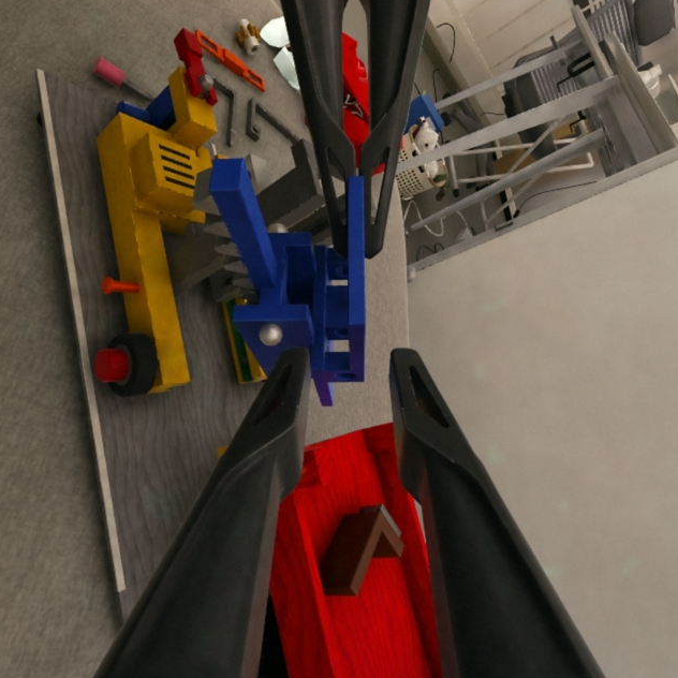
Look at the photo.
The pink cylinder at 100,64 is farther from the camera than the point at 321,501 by ninety-seven millimetres.
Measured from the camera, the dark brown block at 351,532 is one hundred eighty-two millimetres away.
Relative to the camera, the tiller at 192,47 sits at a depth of two hundred fifty-three millimetres.
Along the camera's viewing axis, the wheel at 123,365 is two hundred millimetres out.
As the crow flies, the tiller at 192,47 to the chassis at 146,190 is ninety-seven millimetres.
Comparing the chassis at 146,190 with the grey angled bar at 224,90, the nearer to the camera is the chassis.
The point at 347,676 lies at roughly one hundred seventy-one millimetres from the camera.
